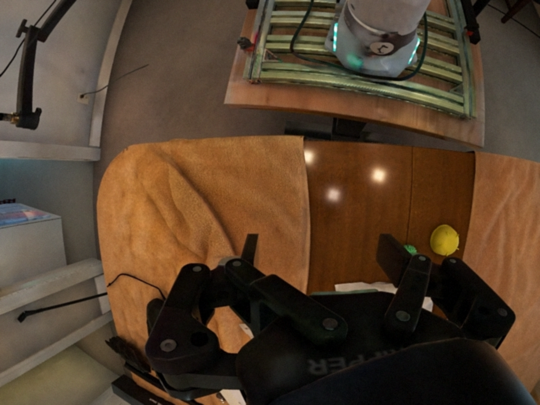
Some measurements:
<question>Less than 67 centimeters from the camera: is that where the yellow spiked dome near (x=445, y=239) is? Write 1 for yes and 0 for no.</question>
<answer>1</answer>
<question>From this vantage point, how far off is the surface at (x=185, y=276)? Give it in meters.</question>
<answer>approx. 0.098 meters</answer>
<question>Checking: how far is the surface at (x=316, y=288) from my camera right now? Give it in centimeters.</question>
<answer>approx. 44.7 centimeters</answer>
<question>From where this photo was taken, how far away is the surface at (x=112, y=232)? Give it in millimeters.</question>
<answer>approx. 551 millimeters</answer>
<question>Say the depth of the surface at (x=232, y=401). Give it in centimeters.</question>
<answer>approx. 43.9 centimeters</answer>
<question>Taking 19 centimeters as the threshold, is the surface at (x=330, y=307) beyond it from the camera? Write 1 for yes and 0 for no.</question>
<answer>0</answer>
